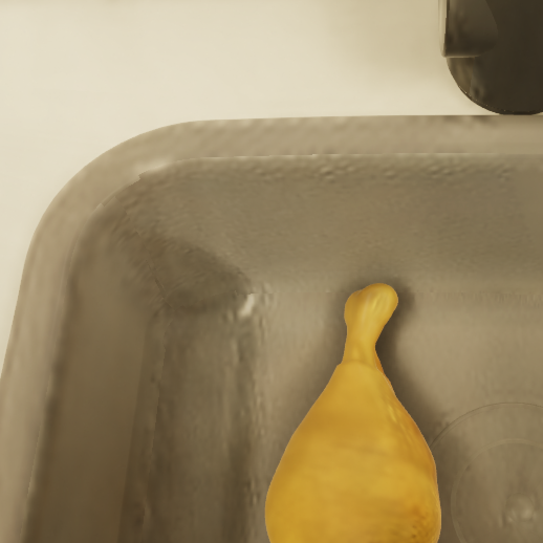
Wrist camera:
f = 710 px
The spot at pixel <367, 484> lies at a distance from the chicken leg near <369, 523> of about 9 mm.
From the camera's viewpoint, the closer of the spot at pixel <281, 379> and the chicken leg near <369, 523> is the chicken leg near <369, 523>.
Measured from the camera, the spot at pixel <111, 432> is 199 mm away.
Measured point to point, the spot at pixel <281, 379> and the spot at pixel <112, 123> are 93 mm apart.
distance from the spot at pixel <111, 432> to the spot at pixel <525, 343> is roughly 127 mm
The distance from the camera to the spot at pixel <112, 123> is 194 mm.
